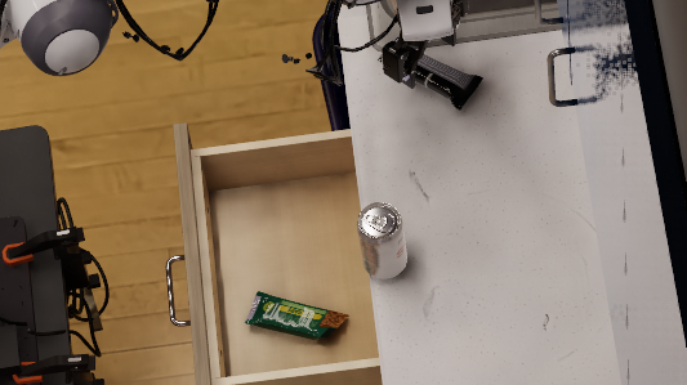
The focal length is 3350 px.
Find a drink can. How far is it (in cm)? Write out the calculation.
Pixel: (378, 215)
Endpoints: (359, 243), (404, 237)
Size in pixels = √((404 - 359)² + (243 - 237)²) = 45 px
Physical size ≈ 5.7 cm
Depth = focal length × physical size / size in pixels = 3350 × 5.7 / 45 = 424.3 cm
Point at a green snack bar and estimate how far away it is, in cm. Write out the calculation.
Pixel: (300, 319)
Endpoints: (251, 307), (336, 329)
Size in pixels = √((336 - 251)² + (329 - 307)²) = 88 px
Physical size ≈ 12.1 cm
Depth = focal length × physical size / size in pixels = 3350 × 12.1 / 88 = 460.6 cm
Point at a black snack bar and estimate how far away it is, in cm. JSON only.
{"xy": [446, 86], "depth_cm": 440.7}
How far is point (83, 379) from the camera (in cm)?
439.7
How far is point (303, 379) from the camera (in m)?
4.301
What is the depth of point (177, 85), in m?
5.516
